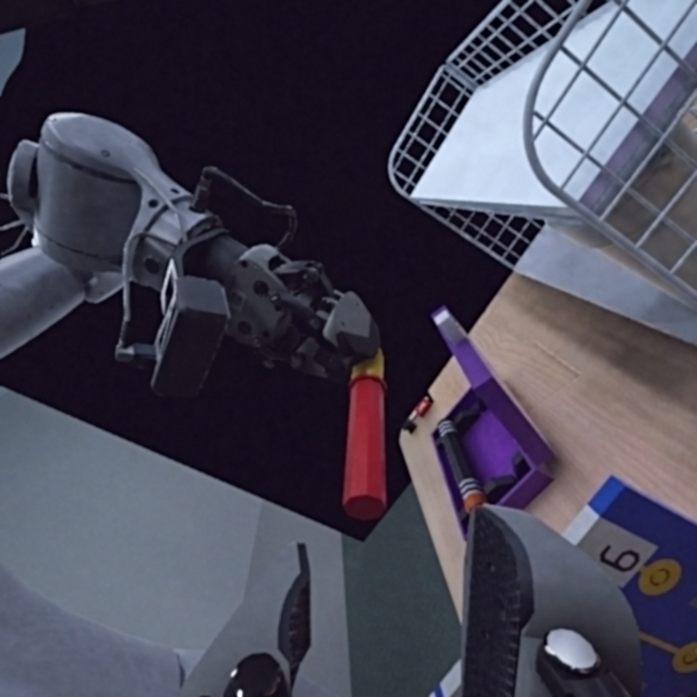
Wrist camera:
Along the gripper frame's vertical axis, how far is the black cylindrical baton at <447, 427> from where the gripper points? 12.6 cm down
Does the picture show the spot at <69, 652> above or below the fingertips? below
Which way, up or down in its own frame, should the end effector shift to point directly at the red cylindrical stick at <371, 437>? down
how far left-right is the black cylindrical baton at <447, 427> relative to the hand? 11.7 cm right
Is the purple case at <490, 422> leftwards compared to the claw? no
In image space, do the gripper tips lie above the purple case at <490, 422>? no
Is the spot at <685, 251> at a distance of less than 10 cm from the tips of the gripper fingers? no
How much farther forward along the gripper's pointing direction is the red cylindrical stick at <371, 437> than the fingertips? 12.9 cm
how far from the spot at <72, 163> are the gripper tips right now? 32.0 cm
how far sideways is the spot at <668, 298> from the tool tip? 26.2 cm right
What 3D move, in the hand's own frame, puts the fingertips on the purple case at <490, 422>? 16.3 cm right / 10.9 cm down / 36.3 cm forward
